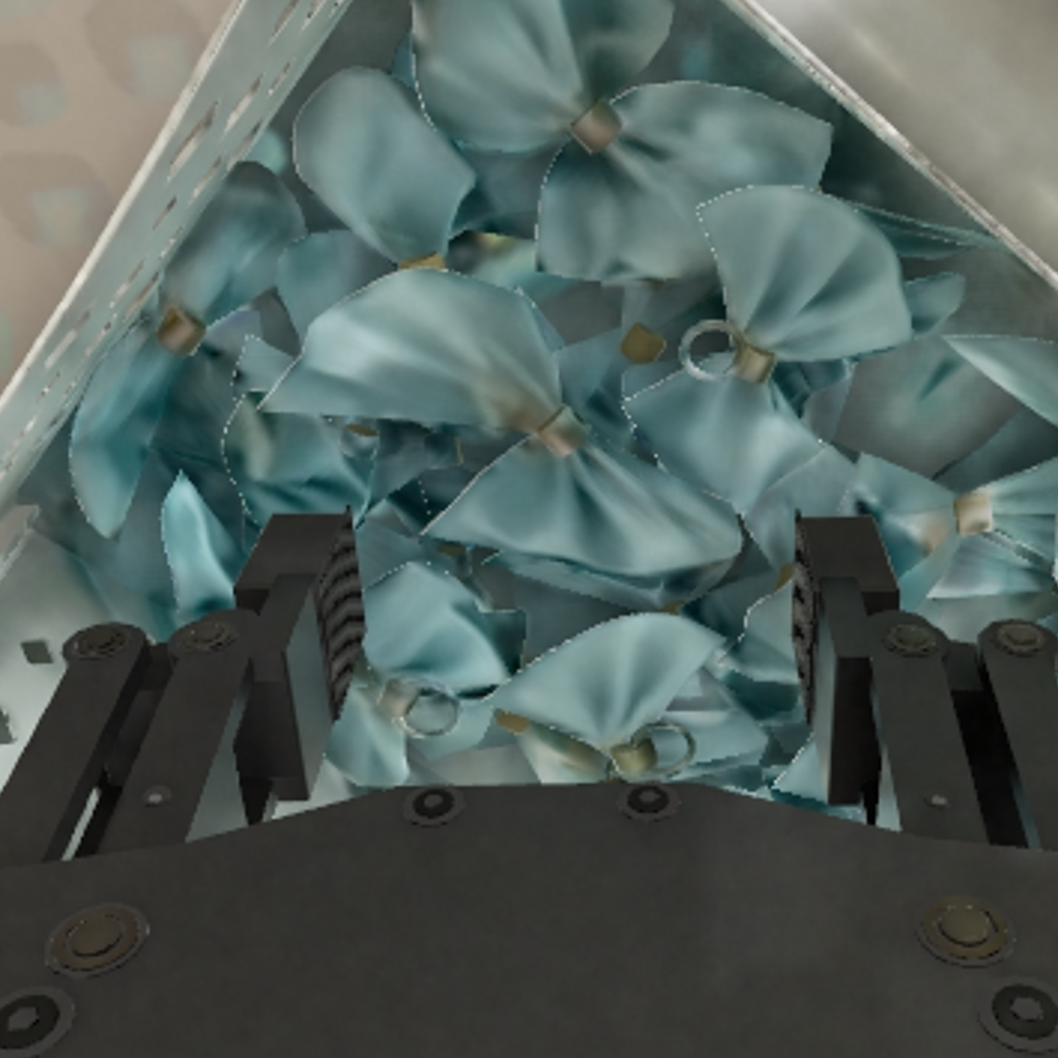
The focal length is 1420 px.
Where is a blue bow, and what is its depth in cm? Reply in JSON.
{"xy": [404, 360], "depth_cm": 17.2}
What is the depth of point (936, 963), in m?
0.10
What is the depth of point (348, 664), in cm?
15.8
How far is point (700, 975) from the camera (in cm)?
9.4
